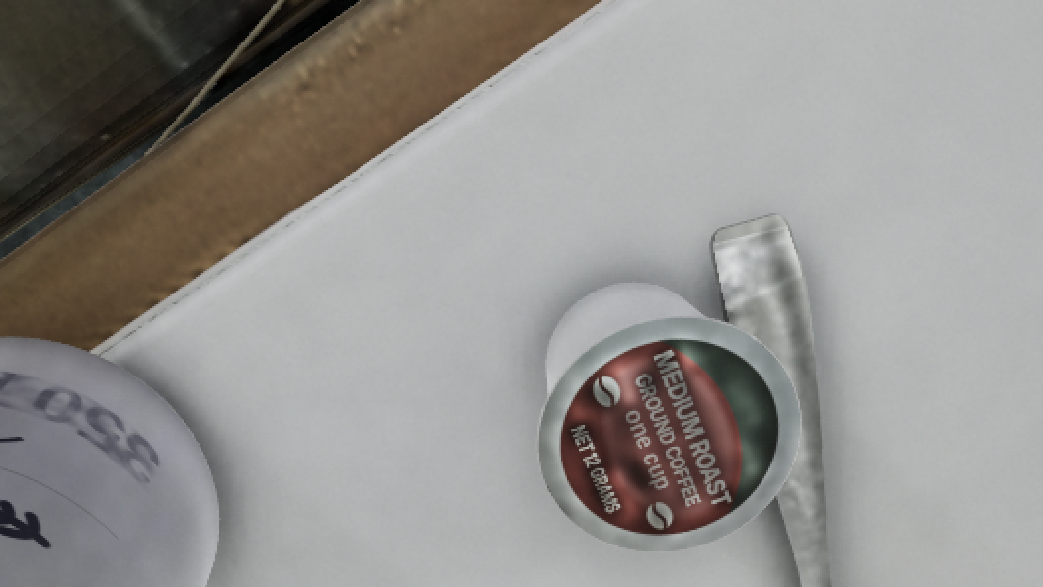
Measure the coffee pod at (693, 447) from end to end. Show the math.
Physical size ≈ 5.2 cm
Endpoints: (545, 367), (778, 493)
Size in the image = √((778 − 545)² + (493 − 367)²) = 265 px
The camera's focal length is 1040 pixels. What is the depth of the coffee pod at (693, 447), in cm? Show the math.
Depth = focal length × physical size ÷ size in the image = 1040 × 5.2 ÷ 265 = 20.4 cm
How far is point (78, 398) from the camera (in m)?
0.22
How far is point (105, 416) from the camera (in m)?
0.22
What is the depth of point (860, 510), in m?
0.25
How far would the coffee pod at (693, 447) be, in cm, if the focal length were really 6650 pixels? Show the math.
Depth = focal length × physical size ÷ size in the image = 6650 × 5.2 ÷ 265 = 130.5 cm
